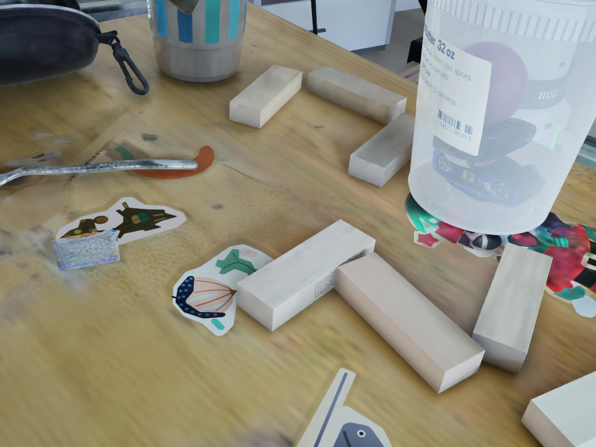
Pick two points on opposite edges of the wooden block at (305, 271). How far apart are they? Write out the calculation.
Physical size: about 2.8 cm
Opposite edges: (290, 250), (322, 295)
Apparent size = sqrt((322 - 290)^2 + (295 - 250)^2) = 55 px
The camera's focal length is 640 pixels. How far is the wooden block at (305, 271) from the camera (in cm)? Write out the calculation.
Distance from the camera = focal length * physical size / apparent size = 640 * 2.8 / 55 = 32.6 cm
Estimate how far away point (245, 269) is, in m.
0.330
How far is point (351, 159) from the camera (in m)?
0.404
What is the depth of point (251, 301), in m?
0.298
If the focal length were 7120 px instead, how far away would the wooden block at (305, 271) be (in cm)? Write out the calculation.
Distance from the camera = focal length * physical size / apparent size = 7120 * 2.8 / 55 = 362.5 cm
